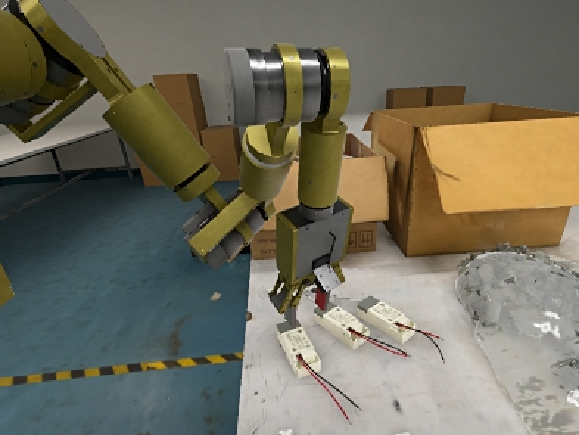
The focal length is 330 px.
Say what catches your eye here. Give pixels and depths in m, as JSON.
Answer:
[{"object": "brown cardboard box", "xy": [483, 154], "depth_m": 0.664}, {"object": "white module", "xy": [296, 342], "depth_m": 0.532}]

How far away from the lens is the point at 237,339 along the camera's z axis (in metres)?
1.688

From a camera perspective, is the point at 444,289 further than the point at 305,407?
Yes

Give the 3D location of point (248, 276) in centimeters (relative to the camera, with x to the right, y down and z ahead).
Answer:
(-26.3, 41.8, 225.5)

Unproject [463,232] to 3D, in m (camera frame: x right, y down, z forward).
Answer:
(0.429, 0.041, 0.784)

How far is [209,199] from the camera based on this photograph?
51.9cm

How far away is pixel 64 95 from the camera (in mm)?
461

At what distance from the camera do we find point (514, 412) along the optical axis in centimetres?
41.3

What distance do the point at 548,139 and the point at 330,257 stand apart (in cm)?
57.8

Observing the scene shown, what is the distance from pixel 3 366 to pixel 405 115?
7.087ft

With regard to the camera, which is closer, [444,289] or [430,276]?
[444,289]

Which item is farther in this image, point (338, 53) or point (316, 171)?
point (316, 171)

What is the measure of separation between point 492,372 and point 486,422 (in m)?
0.093

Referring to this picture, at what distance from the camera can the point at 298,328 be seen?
565mm

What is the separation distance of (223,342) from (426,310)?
130.3cm

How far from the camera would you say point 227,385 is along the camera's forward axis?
1.426 meters

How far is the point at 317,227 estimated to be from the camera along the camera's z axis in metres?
0.396

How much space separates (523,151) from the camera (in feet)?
2.174
